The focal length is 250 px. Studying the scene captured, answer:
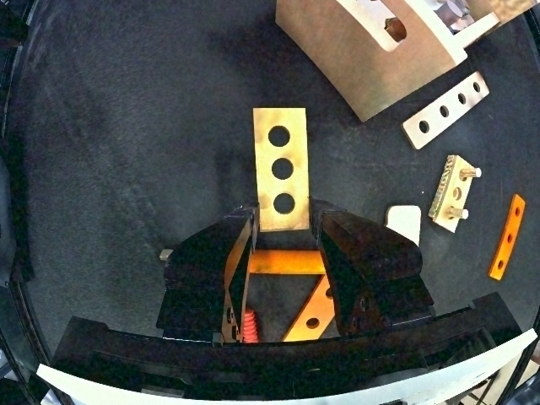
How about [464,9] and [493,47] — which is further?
[493,47]

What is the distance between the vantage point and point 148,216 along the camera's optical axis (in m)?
0.210

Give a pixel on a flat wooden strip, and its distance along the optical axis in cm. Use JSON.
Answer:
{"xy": [429, 113], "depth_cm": 19.8}

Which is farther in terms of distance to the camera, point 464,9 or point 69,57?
point 69,57

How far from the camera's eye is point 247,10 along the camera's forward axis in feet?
0.635

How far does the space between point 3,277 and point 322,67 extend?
45.3 cm

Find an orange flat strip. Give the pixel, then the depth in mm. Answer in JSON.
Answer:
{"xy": [501, 255], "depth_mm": 212}

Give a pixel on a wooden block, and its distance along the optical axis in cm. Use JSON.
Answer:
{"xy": [295, 182], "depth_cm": 14.0}

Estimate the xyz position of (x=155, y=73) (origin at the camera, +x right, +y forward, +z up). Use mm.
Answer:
(-109, 198, 122)

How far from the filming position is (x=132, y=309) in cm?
21.8

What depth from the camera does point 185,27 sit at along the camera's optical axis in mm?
194

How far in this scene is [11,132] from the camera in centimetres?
20.0

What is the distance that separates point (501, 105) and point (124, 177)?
440mm

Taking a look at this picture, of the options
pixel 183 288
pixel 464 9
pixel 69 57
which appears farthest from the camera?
pixel 69 57

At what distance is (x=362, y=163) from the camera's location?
207 mm

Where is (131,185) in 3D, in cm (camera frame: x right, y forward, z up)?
(-12.9, 20.7, 1.6)

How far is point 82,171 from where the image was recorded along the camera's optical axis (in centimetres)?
20.6

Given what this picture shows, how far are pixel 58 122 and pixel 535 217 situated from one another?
0.633 meters

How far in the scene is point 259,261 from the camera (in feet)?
0.635

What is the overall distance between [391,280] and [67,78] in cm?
34.4
